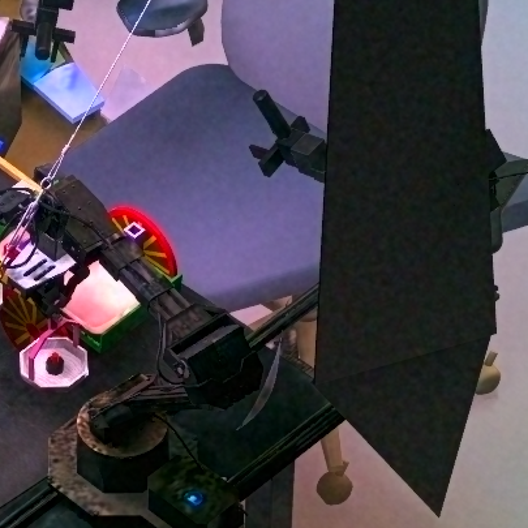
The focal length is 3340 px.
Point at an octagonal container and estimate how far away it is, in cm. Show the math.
Location: (29, 369)
Endpoints: (54, 320), (54, 392)
Apparent span = 392 − 320 = 72 px
Actual span ≈ 10.2 cm
Depth = focal length × actual span ÷ apparent span = 3340 × 10.2 ÷ 72 = 473.2 cm
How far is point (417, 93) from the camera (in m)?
4.205
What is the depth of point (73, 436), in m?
4.600
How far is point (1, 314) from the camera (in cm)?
472.4
